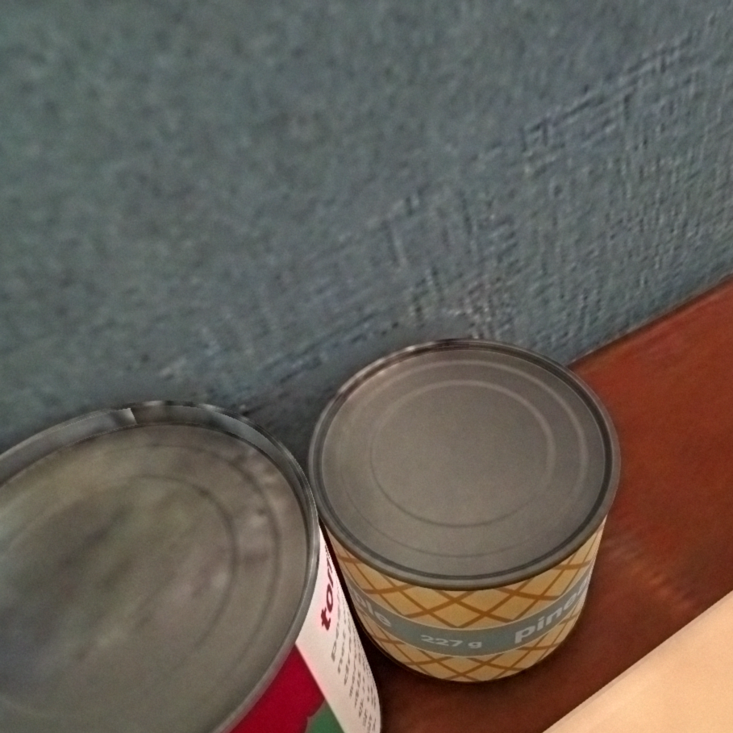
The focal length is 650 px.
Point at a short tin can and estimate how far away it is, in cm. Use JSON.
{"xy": [430, 461], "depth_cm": 13.5}
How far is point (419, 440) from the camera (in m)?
0.138
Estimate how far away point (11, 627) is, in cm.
9.0
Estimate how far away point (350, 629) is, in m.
0.116
